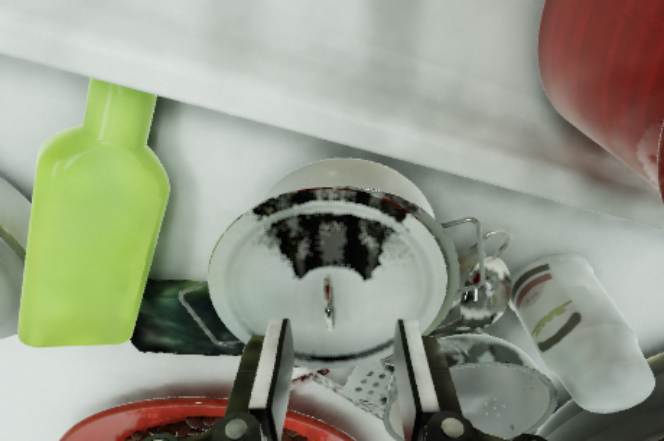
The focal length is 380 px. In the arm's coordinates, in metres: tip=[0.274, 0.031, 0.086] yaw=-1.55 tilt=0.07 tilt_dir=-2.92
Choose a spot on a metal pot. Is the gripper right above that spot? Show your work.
Metal pot: pixel (363, 170)
Where the gripper would land: (343, 293)
Error right in the image ≈ 0.008 m
Error up in the image ≈ 0.041 m
Image right, in the arm's axes = (cos(yaw), sin(yaw)) = (cos(-1.55), sin(-1.55)) = (0.021, -1.000)
Image up, in the arm's axes = (-sin(yaw), cos(yaw)) = (1.000, 0.021)
Move = error right · image right + error up · image up = 0.008 · (0.021, -1.000) + 0.041 · (1.000, 0.021) = (0.041, -0.007) m
Target = tip + move = (0.274, 0.031) + (0.041, -0.007) = (0.315, 0.024) m
Distance to move = √(0.041² + (-0.007)²) = 0.042 m
Lined up (within 0.02 m)? 0.042 ≥ 0.02, so no
